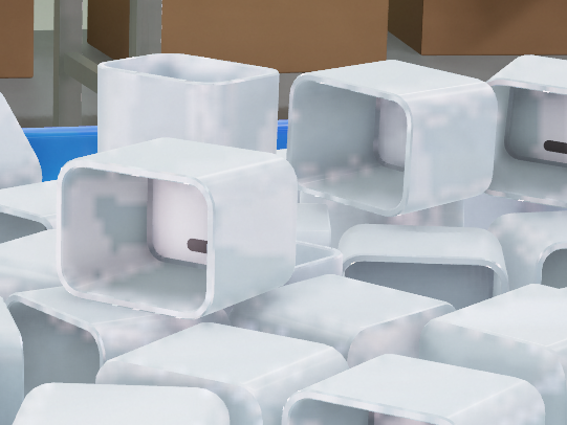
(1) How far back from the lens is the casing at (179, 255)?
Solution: 53.8 cm
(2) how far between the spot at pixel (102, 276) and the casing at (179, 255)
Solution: 2.1 cm
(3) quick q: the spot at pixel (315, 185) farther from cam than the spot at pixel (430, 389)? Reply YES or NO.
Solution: YES
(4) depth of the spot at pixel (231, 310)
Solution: 53.7 cm
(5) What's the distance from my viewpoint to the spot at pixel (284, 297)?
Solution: 52.2 cm
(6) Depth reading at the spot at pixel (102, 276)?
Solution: 52.4 cm
